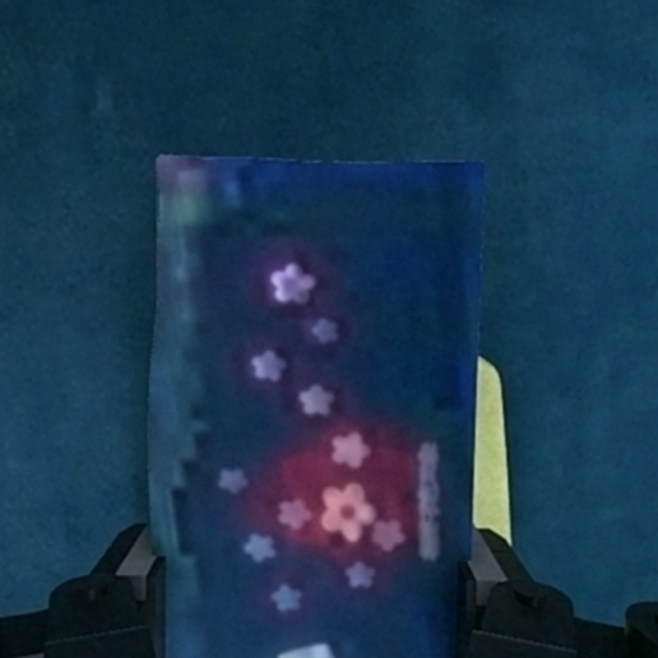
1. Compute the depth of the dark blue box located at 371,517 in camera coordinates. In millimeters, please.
about 119 millimetres
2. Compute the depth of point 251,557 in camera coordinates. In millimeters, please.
about 119 millimetres
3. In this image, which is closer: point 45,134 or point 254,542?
point 254,542
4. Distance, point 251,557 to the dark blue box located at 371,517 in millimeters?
about 22 millimetres
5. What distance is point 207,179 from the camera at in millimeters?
about 112 millimetres
